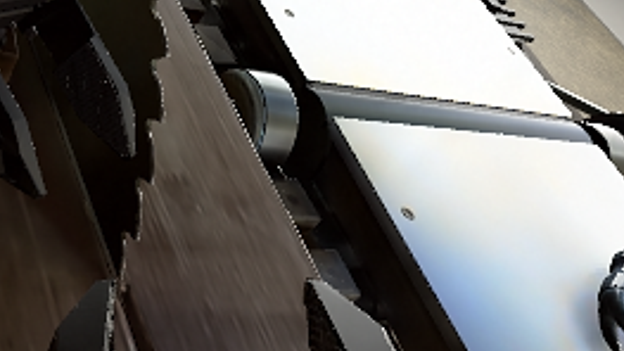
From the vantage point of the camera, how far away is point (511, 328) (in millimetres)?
638

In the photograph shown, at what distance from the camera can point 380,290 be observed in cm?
65.4

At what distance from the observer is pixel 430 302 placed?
61.4cm

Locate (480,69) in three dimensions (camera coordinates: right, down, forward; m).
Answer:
(0.175, -0.113, 0.941)

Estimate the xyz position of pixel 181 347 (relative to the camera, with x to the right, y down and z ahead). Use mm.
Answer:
(-68, 91, 415)

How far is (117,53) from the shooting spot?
428 mm

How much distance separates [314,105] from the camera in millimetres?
711

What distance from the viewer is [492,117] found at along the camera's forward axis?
0.876m

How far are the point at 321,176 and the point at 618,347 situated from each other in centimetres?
26.4

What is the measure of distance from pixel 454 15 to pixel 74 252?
69.9cm

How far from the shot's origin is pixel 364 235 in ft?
2.196

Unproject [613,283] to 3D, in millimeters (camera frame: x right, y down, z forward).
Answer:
(240, 90, 724)

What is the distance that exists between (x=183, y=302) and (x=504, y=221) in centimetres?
38.3

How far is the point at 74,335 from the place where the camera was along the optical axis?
0.113 meters

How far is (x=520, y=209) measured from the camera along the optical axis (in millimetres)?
774
